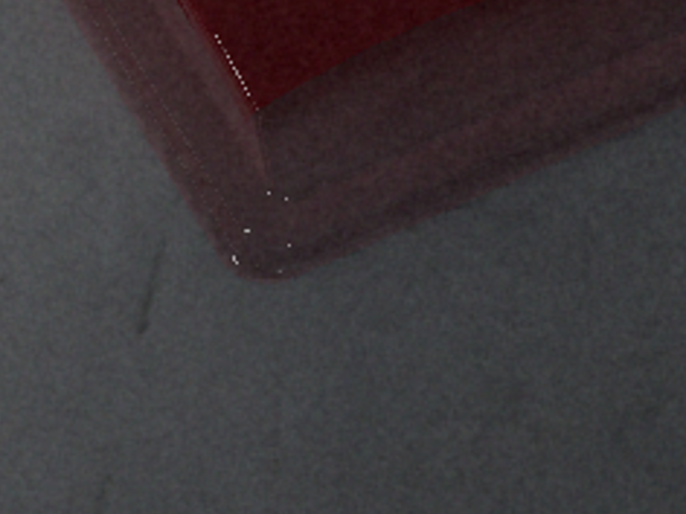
| est. distance point [556, 309] to point [332, 384] (cm) | 5 |
| est. distance point [129, 187] to point [623, 341] (cm) | 11 |
| est. distance point [283, 393] to point [164, 259] (cm) | 4 |
| point [623, 341] camera depth (cm) | 72 |
| point [332, 384] depth estimate (cm) | 72 |
| point [164, 259] observed depth (cm) | 73 |
